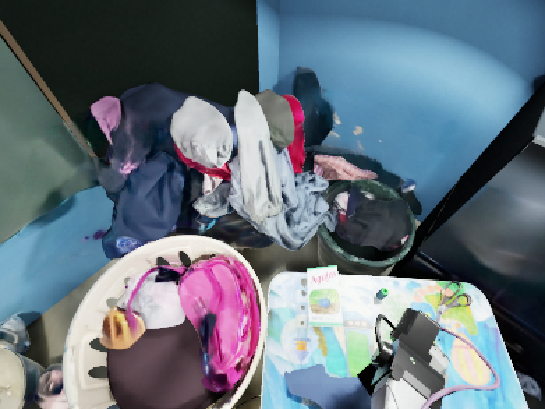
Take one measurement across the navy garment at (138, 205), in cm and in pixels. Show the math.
Physical size ≈ 17.8 cm
Edge pixels: (117, 195), (175, 224)
Size in pixels = √((175 − 117)² + (224 − 195)²) = 65 px
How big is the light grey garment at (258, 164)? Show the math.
Physical size ≈ 40.4 cm
Edge pixels: (253, 96), (263, 223)
Size in pixels = √((263 − 253)² + (223 − 96)²) = 127 px
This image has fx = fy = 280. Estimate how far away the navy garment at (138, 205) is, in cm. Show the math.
Depth = focal length × physical size ÷ size in pixels = 280 × 17.8 ÷ 65 = 76.7 cm
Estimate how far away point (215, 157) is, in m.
0.744
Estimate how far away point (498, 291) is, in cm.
83.5
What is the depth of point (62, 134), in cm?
82.6
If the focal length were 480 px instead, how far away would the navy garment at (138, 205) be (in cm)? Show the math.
Depth = focal length × physical size ÷ size in pixels = 480 × 17.8 ÷ 65 = 131.4 cm
